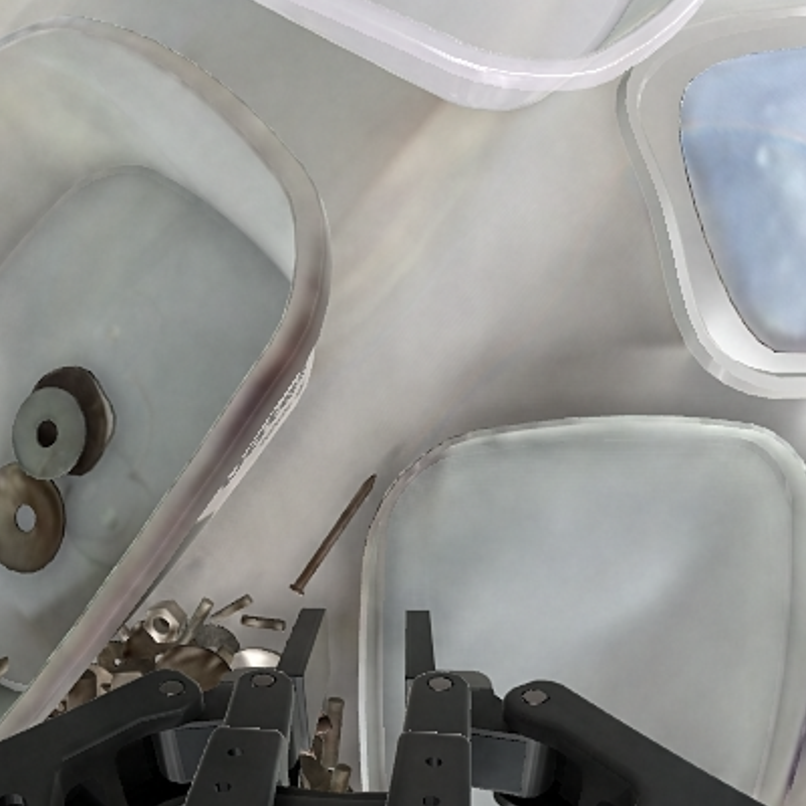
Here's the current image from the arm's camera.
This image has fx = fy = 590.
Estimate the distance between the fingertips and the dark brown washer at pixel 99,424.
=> 98 mm.
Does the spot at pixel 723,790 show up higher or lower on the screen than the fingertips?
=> Lower.
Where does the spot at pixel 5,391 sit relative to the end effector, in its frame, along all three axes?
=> Left: 118 mm, then up: 69 mm, then forward: 13 mm.
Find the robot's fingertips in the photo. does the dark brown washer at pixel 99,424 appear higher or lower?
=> Higher.
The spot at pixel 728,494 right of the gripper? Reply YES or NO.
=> YES.
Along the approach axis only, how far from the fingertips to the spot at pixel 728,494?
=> 22 mm.
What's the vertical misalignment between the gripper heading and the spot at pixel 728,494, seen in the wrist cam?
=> Up: 35 mm.
